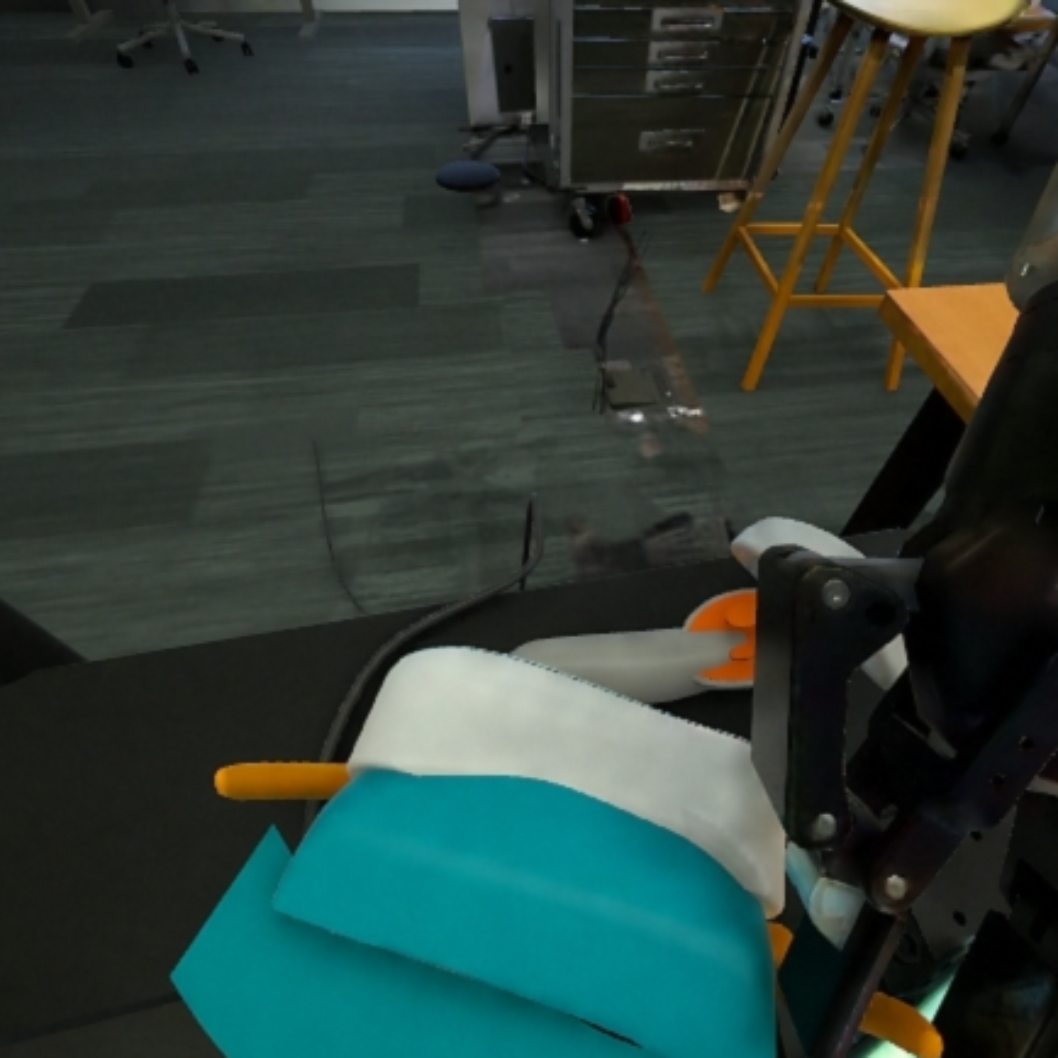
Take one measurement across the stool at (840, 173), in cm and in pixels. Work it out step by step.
True size ≈ 40.9 cm
Edge pixels: (773, 147), (935, 211)
Size in pixels = √((935 - 773)² + (211 - 147)²) = 174 px
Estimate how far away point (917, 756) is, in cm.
12.7
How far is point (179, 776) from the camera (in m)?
0.277
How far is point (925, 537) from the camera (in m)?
0.134
